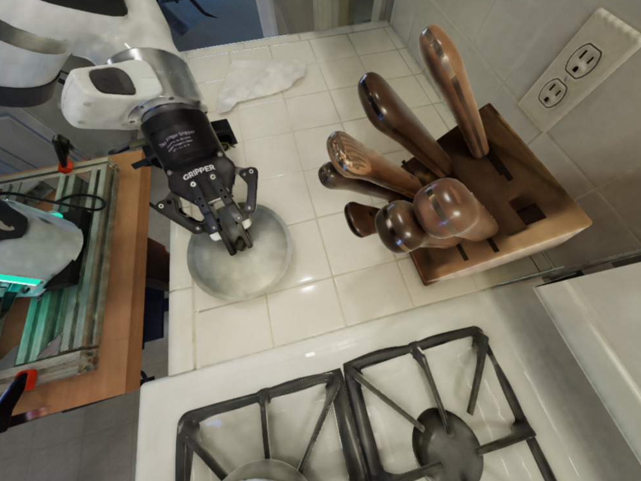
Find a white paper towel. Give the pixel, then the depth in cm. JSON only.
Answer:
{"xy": [252, 78], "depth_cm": 54.3}

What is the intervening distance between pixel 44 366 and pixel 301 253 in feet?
1.644

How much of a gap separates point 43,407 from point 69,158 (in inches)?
21.34

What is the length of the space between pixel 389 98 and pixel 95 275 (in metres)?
0.637

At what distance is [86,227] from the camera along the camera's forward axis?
0.500 metres

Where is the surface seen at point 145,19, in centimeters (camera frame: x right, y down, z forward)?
(-17.7, -22.4, 22.8)

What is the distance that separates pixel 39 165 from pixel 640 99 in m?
2.054

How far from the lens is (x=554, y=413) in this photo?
0.929 feet

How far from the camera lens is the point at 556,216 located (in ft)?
0.467

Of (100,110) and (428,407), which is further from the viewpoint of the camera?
(428,407)

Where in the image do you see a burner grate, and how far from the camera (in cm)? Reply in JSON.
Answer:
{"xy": [334, 388], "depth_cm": 28.7}

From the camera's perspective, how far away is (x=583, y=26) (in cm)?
25.4

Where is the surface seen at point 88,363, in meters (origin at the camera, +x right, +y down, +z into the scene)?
(-0.430, 0.229, 0.415)

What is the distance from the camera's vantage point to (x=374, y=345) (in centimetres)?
32.6

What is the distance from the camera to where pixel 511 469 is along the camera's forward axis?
0.276 metres

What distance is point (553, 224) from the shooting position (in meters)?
0.143

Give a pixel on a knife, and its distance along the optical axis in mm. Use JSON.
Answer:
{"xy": [399, 128], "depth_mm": 114}

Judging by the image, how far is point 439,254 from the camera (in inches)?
7.54

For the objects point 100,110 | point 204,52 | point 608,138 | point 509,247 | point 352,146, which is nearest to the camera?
point 352,146

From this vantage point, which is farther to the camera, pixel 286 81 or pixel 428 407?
pixel 286 81
